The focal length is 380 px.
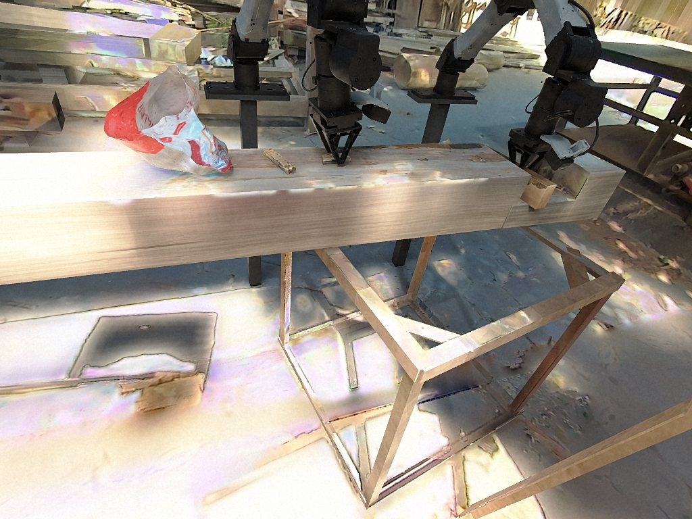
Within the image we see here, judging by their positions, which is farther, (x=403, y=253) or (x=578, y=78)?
(x=403, y=253)

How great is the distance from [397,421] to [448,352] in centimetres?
16.8

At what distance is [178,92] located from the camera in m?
0.627

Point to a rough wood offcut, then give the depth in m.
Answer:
(267, 152), 0.698 m

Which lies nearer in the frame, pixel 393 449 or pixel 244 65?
pixel 393 449

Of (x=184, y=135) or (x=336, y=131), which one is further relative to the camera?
(x=336, y=131)

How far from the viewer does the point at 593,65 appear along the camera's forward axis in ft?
2.320

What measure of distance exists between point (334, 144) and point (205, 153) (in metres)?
0.215

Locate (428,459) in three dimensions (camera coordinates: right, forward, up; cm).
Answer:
(21.4, 97.4, -51.6)

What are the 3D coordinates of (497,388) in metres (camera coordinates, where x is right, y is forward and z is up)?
(0.465, 1.161, -0.399)

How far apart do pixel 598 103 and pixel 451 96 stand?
21.21 inches

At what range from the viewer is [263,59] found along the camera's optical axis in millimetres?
940

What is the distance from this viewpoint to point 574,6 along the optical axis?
712 mm

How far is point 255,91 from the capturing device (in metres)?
0.961

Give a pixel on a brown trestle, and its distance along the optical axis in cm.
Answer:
(478, 341), 59.6 cm

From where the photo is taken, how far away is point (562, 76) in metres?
0.708

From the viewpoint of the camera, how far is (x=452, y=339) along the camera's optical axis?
23.28 inches

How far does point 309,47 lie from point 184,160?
2.068 metres

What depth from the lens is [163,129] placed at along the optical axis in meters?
0.552
